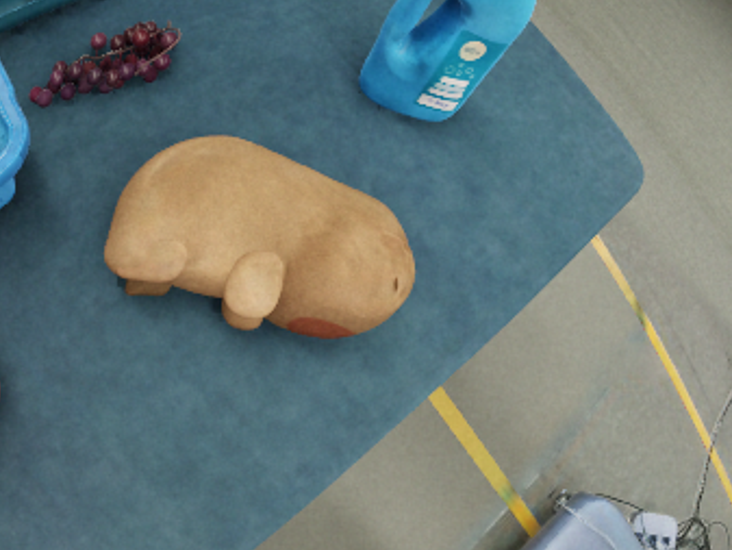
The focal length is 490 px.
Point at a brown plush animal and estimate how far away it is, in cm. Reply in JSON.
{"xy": [259, 225], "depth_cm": 33.6}
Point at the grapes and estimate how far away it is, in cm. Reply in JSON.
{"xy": [109, 77], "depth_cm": 39.1}
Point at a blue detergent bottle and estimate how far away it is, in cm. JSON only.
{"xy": [446, 59], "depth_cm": 41.5}
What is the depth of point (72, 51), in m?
0.411
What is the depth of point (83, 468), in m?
0.336
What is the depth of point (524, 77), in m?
0.599
